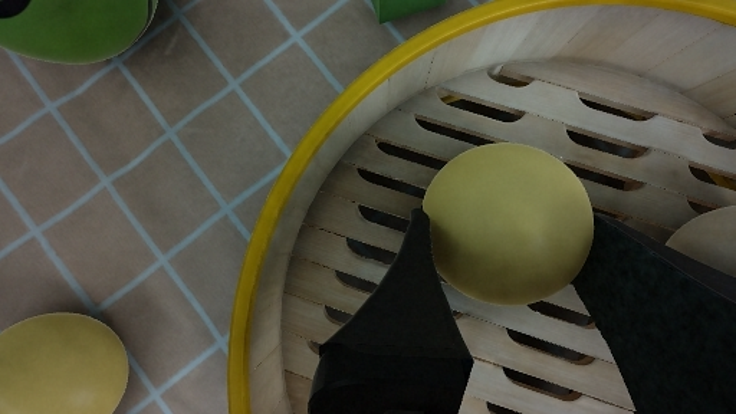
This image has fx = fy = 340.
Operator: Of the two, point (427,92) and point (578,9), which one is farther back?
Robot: Point (427,92).
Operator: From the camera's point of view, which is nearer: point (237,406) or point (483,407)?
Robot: Point (237,406).
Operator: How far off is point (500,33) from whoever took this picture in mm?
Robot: Approximately 114 mm.
